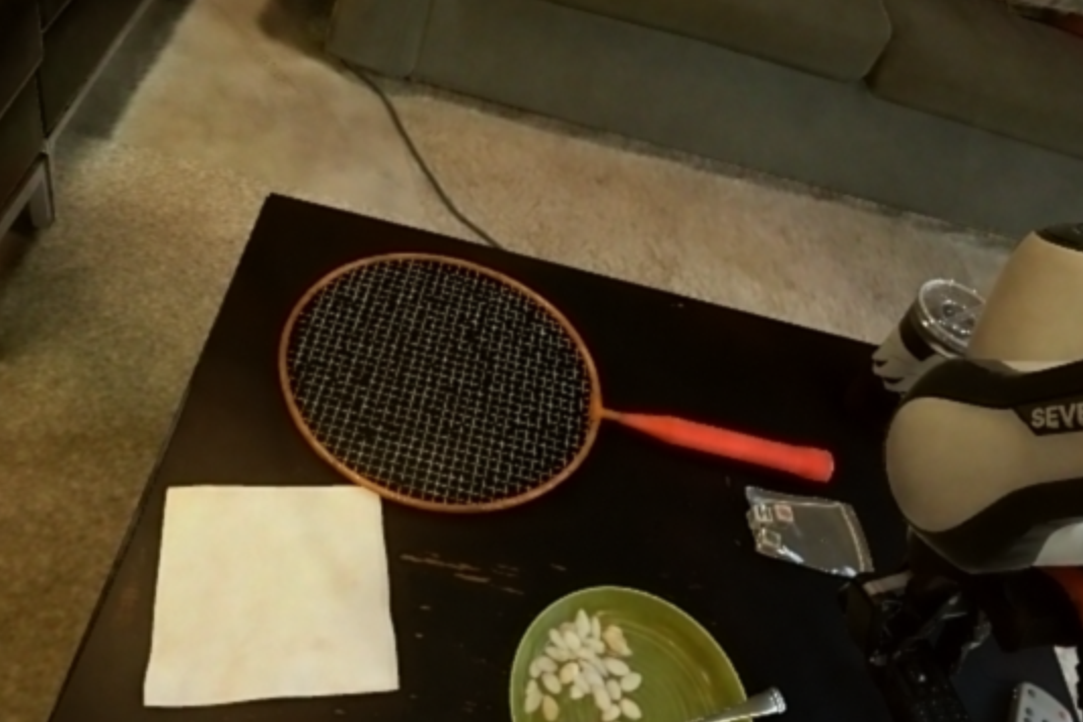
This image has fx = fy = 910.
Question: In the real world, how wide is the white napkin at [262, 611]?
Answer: 16.4 cm

